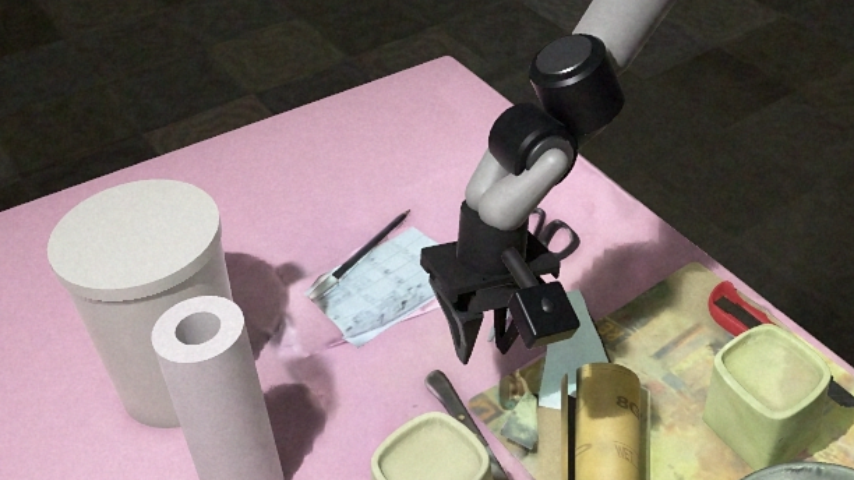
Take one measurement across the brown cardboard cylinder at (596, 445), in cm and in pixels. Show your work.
Actual size ≈ 6.9 cm
Opposite edges: (560, 445), (638, 445)
Apparent size = 638 - 560 = 78 px
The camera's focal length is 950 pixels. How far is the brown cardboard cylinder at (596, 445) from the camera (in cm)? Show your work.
Distance = focal length · actual size / apparent size = 950 · 6.9 / 78 = 84.0 cm
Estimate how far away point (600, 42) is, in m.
0.74
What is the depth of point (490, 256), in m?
0.76
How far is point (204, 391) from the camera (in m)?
0.72
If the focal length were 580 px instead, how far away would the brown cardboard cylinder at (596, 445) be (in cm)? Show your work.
Distance = focal length · actual size / apparent size = 580 · 6.9 / 78 = 51.3 cm
